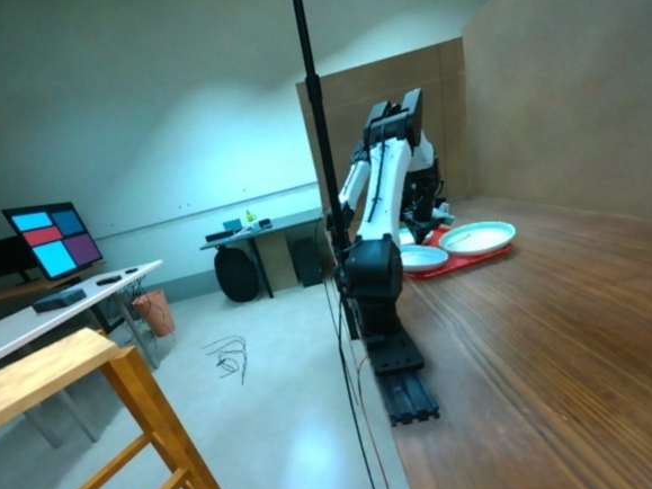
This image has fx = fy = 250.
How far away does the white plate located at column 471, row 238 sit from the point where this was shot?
0.791 m
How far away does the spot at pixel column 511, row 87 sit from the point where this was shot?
1.080 m
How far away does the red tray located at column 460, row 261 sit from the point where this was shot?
0.689 m
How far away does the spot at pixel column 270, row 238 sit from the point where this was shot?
2.456 m
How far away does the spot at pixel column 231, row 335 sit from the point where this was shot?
1.948 m
